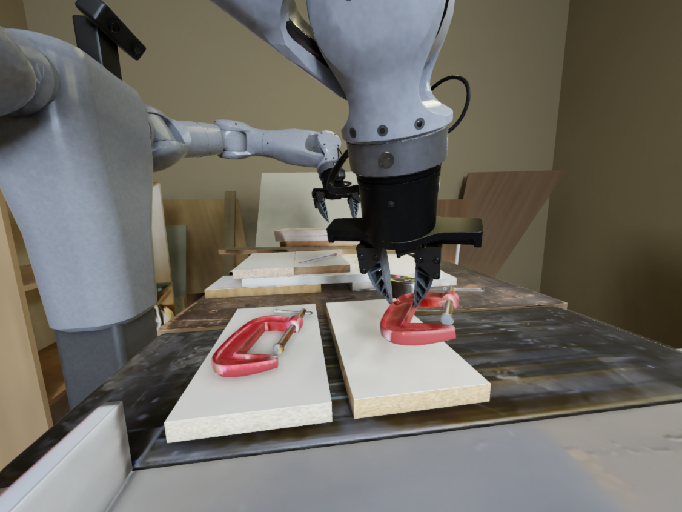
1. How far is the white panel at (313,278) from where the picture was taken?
I'd estimate 22.7 in.
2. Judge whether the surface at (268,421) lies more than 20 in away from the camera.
No.
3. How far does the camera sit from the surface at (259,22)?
Roughly 5.6 in.
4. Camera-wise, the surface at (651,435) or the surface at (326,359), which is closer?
I'd say the surface at (651,435).
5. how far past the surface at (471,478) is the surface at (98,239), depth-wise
It's 9.5 in farther away.
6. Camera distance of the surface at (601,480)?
6.7 in or so.
